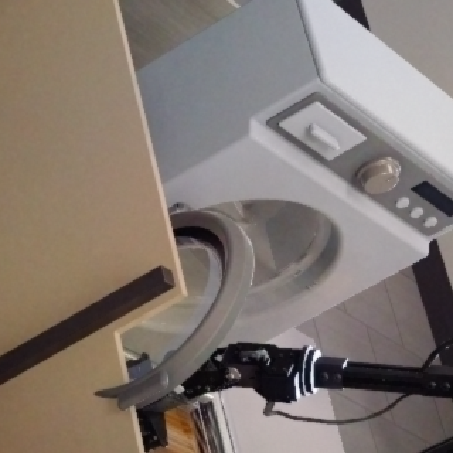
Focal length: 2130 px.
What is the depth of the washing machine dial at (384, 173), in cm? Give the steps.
Real size ≈ 4.9 cm
Edges: (357, 182), (400, 168)
Size in pixels = √((400 - 357)² + (182 - 168)²) = 45 px
Distance = focal length · real size / size in pixels = 2130 · 4.9 / 45 = 231.9 cm
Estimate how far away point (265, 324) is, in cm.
251.6
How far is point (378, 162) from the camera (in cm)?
229.6
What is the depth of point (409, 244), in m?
2.440
